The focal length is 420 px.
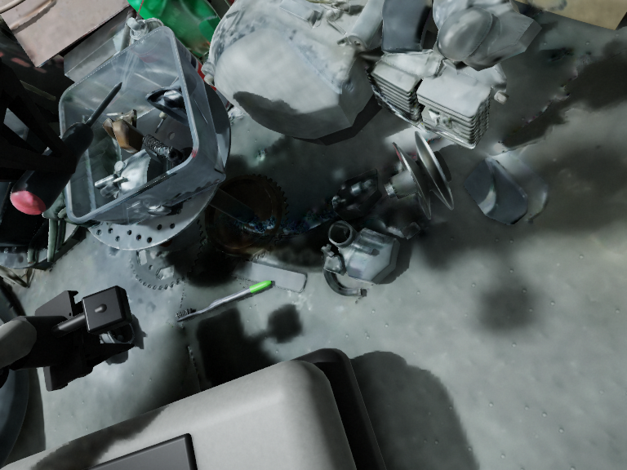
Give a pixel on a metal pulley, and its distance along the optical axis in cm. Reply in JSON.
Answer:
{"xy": [418, 181], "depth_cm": 50.2}

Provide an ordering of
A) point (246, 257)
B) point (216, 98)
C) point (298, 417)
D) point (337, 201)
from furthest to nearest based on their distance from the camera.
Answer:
point (246, 257) > point (337, 201) > point (216, 98) > point (298, 417)

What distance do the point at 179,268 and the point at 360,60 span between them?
449 millimetres

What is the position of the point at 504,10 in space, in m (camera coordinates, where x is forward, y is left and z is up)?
(0.386, -0.177, 0.208)

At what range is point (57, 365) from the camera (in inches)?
19.04

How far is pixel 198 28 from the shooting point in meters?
0.783

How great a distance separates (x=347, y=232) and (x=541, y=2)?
43.4 centimetres

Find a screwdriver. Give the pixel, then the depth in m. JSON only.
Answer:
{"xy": [36, 185], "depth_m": 0.289}

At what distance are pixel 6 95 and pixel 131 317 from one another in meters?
0.270

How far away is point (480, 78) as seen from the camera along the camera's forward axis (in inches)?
19.01

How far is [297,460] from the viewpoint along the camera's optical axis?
0.379 metres

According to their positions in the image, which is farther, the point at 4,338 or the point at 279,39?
the point at 279,39

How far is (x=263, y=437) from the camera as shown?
1.293 feet

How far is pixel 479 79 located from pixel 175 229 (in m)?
0.382

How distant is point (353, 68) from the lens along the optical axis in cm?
53.2

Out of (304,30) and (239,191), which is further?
(239,191)

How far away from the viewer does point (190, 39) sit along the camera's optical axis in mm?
796

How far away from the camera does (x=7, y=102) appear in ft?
0.877

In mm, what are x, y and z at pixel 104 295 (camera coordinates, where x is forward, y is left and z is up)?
(457, 228, -66)

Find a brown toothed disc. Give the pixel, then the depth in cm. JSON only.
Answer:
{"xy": [246, 219], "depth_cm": 68.0}
